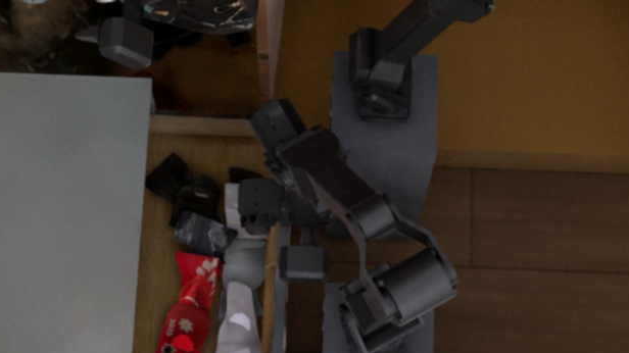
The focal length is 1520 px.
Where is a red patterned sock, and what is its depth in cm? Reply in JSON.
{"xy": [201, 287], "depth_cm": 204.4}
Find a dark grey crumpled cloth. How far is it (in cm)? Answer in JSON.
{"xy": [210, 242], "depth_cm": 202.9}
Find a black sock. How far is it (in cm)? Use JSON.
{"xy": [168, 169], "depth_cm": 209.6}
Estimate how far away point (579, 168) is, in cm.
240.9
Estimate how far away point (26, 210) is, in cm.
195.9
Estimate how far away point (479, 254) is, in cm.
238.3
